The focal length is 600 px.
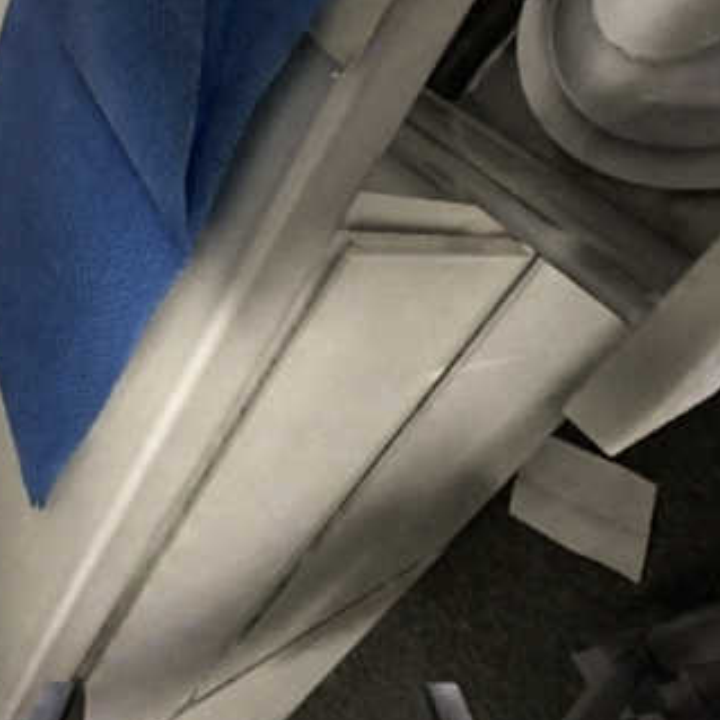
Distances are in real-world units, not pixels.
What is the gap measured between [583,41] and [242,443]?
0.827 feet

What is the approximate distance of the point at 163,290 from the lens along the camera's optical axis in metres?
0.221

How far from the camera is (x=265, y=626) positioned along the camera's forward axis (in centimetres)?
67.2

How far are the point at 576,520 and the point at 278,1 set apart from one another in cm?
104.0

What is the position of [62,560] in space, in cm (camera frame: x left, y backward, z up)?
(15.1, -30.6, -9.3)

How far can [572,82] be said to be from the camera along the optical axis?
0.289 metres

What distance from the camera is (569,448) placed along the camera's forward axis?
1.093 m

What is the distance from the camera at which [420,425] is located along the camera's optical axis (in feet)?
1.651

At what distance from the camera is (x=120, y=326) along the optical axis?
242 millimetres

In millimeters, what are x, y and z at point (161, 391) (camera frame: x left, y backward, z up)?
(83, -239, -9)

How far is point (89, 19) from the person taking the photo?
201 millimetres

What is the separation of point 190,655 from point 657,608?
752 mm

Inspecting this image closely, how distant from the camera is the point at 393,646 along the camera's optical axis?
1.376 metres

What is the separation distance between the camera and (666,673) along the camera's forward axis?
98.7 cm

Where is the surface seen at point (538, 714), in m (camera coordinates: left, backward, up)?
(-0.253, -1.210, -0.527)
